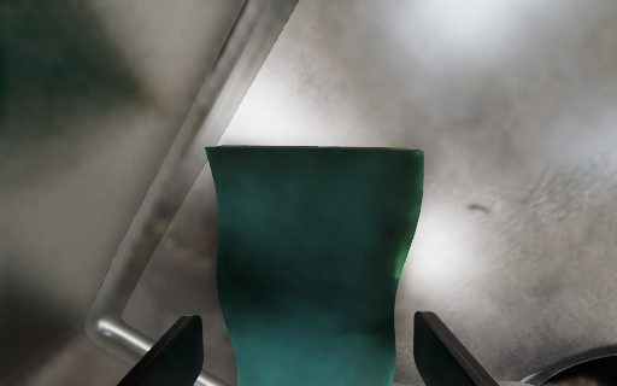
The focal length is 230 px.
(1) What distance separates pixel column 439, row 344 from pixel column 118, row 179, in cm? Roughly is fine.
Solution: Around 11 centimeters
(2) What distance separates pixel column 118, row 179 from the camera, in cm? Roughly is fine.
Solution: Around 7 centimeters
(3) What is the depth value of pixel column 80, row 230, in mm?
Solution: Around 70 millimeters
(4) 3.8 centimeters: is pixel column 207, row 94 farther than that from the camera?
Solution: Yes
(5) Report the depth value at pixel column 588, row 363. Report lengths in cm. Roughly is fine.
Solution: Around 17 centimeters
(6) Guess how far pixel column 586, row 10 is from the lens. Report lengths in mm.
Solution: Around 70 millimeters
